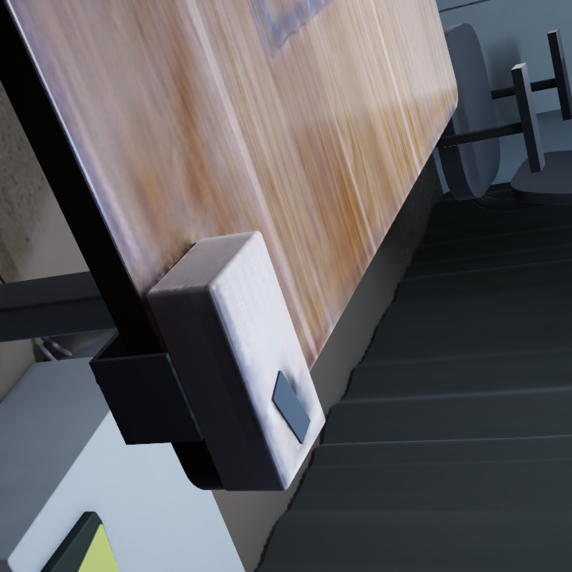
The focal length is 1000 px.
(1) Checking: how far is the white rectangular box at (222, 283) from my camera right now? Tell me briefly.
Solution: Roughly 0.55 m from the viewpoint.
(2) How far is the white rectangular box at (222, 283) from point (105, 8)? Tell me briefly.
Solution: Around 0.17 m.
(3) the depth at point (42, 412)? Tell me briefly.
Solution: Roughly 1.60 m.
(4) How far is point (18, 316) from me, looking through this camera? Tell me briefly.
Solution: Point (18, 316) sits about 1.03 m away.
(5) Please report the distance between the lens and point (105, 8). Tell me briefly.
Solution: It's 0.56 m away.
